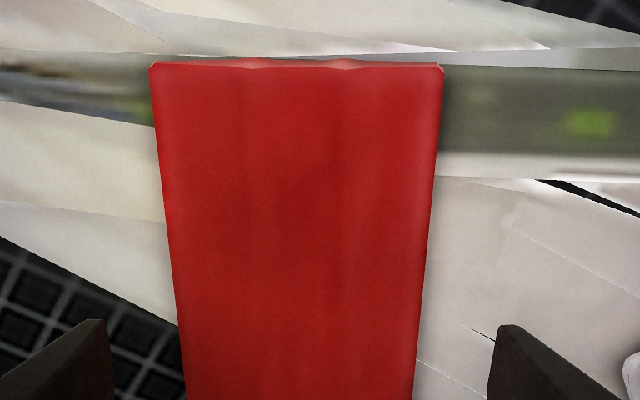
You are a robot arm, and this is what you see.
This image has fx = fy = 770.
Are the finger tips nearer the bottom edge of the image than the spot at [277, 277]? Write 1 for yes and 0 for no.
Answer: 1
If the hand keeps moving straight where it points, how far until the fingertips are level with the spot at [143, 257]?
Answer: roughly 2.5 centimetres
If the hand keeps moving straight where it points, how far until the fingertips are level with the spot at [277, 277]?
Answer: roughly 1.9 centimetres
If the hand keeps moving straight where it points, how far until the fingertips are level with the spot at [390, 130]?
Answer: roughly 1.8 centimetres
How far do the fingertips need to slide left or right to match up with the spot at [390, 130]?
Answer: 1.3 centimetres right
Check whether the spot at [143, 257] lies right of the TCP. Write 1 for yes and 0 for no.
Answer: 0
